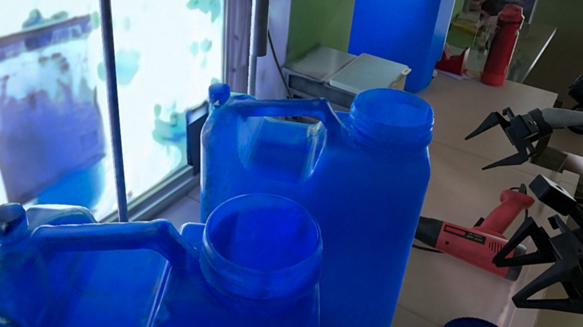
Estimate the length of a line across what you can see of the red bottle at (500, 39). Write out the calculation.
Actual span ~ 27.1 cm
Edge pixels: (486, 83), (512, 4)
Span in the image = sqrt((512 - 486)**2 + (83 - 4)**2) = 83 px
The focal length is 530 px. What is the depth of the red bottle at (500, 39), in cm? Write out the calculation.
Distance = focal length * actual span / span in the image = 530 * 27.1 / 83 = 173.0 cm
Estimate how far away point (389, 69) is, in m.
1.15
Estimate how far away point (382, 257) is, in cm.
74.2
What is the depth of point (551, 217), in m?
0.71
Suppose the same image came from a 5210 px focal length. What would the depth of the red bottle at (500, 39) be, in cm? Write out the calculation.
Distance = focal length * actual span / span in the image = 5210 * 27.1 / 83 = 1701.1 cm
